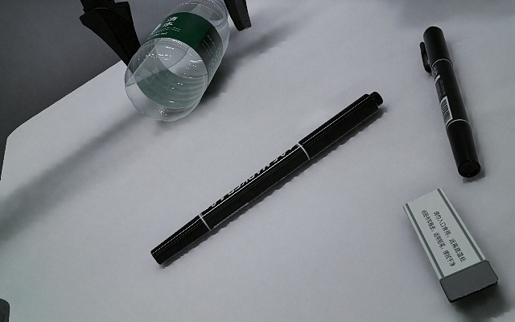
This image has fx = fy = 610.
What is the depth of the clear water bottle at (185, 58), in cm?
47.2
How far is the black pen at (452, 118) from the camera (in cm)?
24.4
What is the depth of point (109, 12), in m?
0.52
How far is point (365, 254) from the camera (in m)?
0.23
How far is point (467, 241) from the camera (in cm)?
19.6
